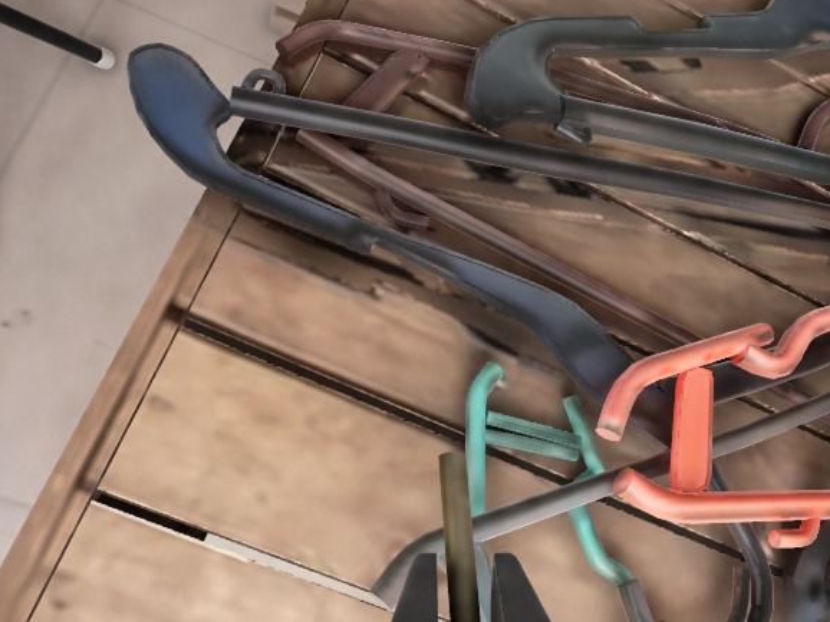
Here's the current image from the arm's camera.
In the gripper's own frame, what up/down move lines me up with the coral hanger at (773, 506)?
6.3 centimeters down

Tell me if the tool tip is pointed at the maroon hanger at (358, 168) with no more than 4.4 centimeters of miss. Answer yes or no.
yes

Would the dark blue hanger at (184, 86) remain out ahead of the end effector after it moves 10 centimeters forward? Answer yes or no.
yes

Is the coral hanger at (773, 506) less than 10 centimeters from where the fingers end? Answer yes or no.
no

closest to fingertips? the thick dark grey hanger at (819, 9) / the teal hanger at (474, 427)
the teal hanger

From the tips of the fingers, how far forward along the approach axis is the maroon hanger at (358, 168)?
13.9 centimeters

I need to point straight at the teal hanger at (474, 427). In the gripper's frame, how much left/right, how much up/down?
0.7 centimeters right; 4.6 centimeters down

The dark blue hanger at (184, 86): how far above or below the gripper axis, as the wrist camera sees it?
3.8 centimeters up

